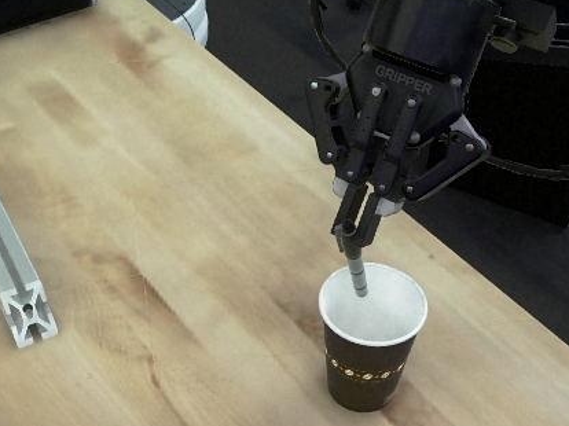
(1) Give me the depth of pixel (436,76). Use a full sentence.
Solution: In this image, the depth of pixel (436,76) is roughly 55.7 cm.
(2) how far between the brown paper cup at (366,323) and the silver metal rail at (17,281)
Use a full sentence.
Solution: The distance of the brown paper cup at (366,323) from the silver metal rail at (17,281) is about 32.4 cm.
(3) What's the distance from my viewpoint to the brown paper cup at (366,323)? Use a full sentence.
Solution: The camera sees the brown paper cup at (366,323) at a depth of 78.5 cm.
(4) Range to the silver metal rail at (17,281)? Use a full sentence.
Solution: From the lens, the silver metal rail at (17,281) is about 82.7 cm away.
